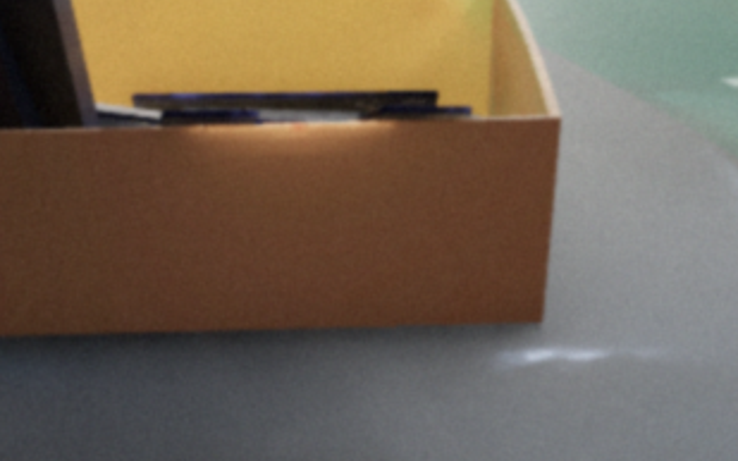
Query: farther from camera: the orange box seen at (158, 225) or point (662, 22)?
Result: point (662, 22)
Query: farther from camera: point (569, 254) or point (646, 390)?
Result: point (569, 254)
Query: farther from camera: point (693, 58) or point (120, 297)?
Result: point (693, 58)
